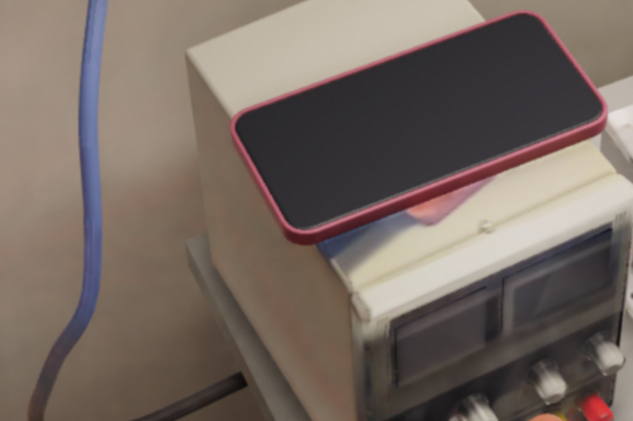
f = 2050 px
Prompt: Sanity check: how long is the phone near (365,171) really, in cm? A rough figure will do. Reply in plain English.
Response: The length of the phone near (365,171) is about 15 cm.

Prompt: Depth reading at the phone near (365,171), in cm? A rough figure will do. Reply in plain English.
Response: The distance from the camera to the phone near (365,171) is 84 cm.

